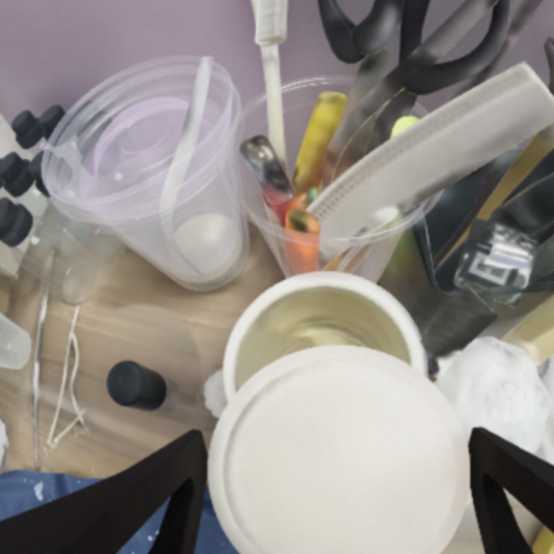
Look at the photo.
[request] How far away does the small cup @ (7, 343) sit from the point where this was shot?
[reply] 0.209 m.
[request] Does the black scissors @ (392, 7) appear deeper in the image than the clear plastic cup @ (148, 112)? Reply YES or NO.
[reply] NO.
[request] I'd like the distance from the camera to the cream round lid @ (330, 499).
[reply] 0.090 m.
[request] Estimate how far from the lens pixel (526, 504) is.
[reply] 0.056 m.
